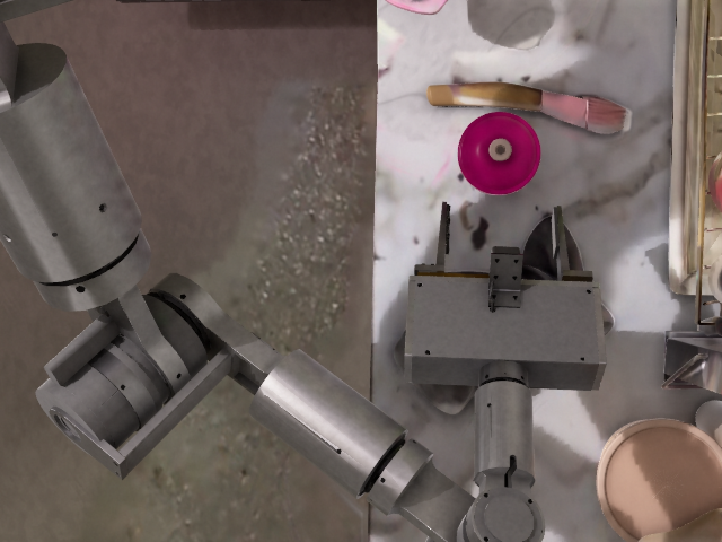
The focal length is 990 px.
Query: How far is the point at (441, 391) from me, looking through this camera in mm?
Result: About 1033 millimeters from the camera.
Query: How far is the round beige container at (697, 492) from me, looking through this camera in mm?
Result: About 945 millimeters from the camera.
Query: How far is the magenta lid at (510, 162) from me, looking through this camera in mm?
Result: About 915 millimeters from the camera.
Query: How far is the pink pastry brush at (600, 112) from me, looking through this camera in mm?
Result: About 1024 millimeters from the camera.
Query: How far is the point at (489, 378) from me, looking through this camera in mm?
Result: About 802 millimeters from the camera.
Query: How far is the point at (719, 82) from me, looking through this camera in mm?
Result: About 1019 millimeters from the camera.
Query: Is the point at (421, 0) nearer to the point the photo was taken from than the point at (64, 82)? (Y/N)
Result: N
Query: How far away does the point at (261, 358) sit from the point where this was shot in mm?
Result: The depth is 815 millimeters.
